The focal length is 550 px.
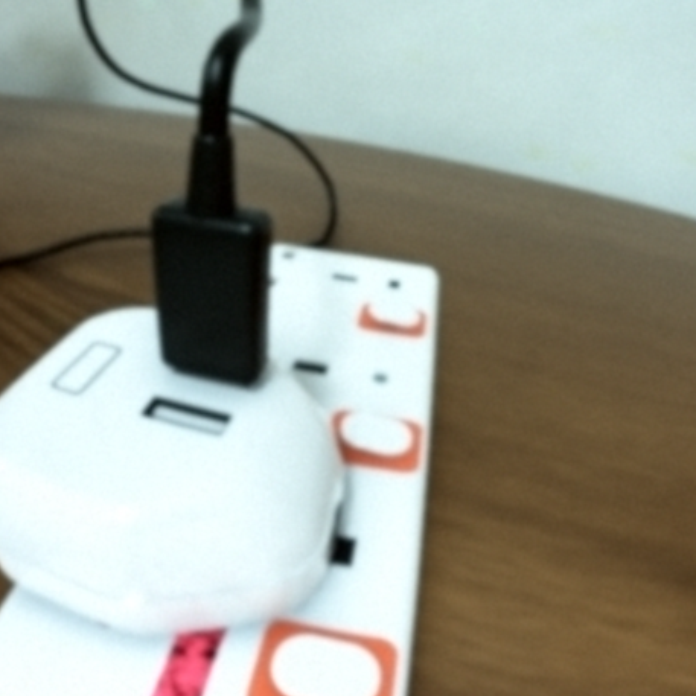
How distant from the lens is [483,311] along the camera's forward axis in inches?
9.14

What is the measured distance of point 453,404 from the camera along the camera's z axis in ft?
0.575

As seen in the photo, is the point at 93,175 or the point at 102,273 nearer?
the point at 102,273

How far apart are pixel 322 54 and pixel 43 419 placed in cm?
52.3

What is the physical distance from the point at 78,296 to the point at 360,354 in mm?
135

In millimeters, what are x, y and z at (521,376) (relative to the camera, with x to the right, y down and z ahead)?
(62, 12, 191)

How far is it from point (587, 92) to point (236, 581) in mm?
485

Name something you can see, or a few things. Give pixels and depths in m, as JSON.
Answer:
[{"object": "black charger cable", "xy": [233, 46], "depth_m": 0.060}, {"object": "large black plug", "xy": [197, 296], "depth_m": 0.073}, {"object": "white usb charger", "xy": [75, 457], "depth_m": 0.065}]

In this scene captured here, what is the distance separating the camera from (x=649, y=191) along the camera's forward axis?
431mm

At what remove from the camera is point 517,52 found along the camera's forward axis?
42.1 centimetres

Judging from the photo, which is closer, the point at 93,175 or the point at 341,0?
the point at 93,175

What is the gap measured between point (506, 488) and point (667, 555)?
0.049m

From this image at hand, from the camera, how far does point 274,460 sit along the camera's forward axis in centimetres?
7.2

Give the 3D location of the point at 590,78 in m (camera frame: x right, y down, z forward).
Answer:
(0.215, -0.232, 0.406)

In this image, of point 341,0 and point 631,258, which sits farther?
point 341,0

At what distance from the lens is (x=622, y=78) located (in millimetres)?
394

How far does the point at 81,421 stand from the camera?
0.231 ft

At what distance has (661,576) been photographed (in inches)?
4.55
